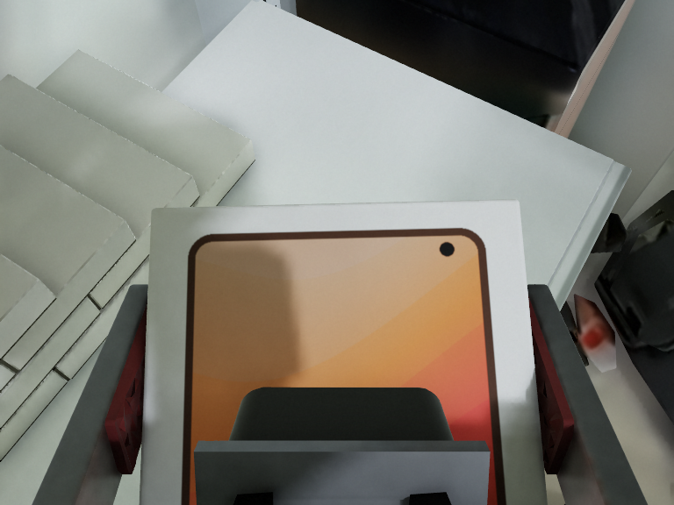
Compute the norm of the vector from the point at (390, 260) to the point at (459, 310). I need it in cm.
about 1.8 centimetres

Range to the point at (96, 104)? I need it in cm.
about 50.6 centimetres

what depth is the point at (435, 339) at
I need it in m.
about 0.135 metres

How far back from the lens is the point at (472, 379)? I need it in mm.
about 133 millimetres

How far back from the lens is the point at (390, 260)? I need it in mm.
about 139 millimetres

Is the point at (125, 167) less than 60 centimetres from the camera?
yep

